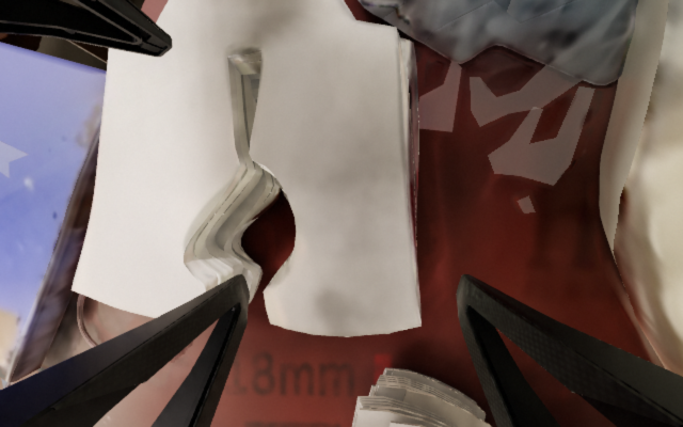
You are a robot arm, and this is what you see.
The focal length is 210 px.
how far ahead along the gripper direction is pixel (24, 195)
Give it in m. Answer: 0.085m
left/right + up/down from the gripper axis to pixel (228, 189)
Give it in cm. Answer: 7.9cm left, 2.5cm up
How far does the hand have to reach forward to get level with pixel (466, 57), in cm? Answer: 14.6cm
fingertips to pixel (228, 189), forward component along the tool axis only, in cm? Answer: 5.8cm
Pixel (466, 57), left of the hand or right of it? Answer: right
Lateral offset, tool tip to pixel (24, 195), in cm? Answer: 27.0cm left
